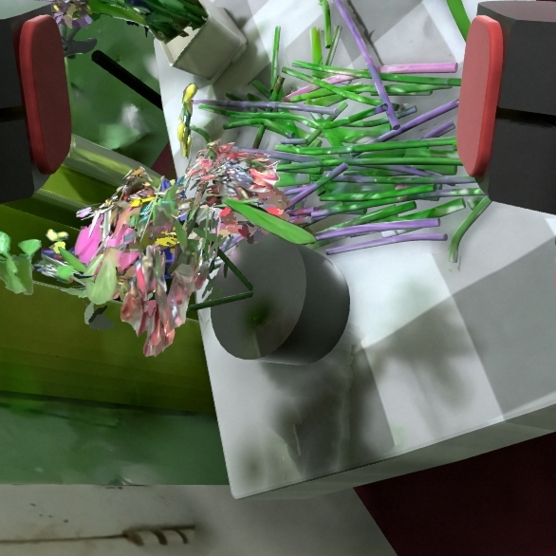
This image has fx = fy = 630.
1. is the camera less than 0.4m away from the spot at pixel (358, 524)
No
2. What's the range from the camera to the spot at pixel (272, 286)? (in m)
0.471
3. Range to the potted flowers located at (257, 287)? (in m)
0.479
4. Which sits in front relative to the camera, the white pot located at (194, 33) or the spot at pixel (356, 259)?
spot at pixel (356, 259)
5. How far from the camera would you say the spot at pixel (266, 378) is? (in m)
0.541
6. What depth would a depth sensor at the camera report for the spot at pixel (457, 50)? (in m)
0.483
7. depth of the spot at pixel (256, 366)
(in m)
0.551
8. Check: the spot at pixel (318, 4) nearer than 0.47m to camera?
No
